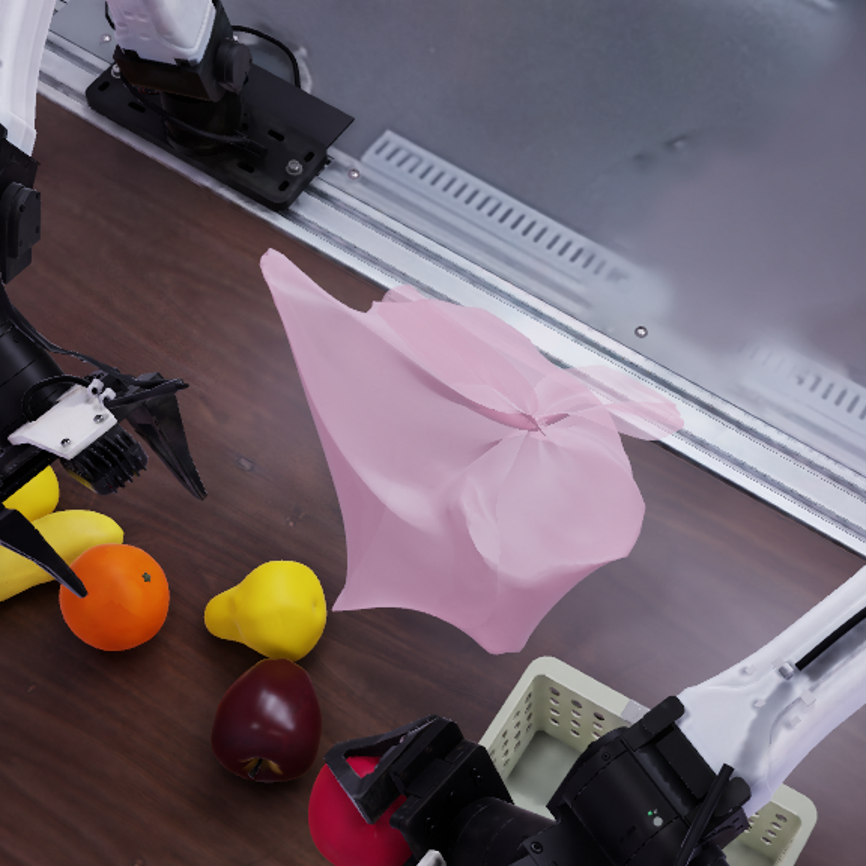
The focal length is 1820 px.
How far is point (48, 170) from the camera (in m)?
1.469
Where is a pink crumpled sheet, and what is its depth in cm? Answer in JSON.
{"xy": [451, 405], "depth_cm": 122.1}
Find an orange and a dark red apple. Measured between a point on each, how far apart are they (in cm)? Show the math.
Orange: pixel (131, 596), depth ≈ 121.8 cm
Dark red apple: pixel (257, 729), depth ≈ 117.0 cm
Difference across the image ≈ 12.5 cm
Depth difference = 121.8 - 117.0 = 4.8 cm
Straight-line distance = √(difference across the image² + depth difference²) = √(12.5² + 4.8²) = 13.4 cm
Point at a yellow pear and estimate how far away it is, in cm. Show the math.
Position in the image: (290, 614)
Edge pixels: (231, 588), (324, 626)
Span in pixels = √((324 - 231)² + (626 - 588)²) = 100 px
True span ≈ 6.9 cm
Distance = focal length × true span / span in pixels = 1820 × 6.9 / 100 = 125.6 cm
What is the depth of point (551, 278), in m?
1.444
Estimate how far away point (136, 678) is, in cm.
125.7
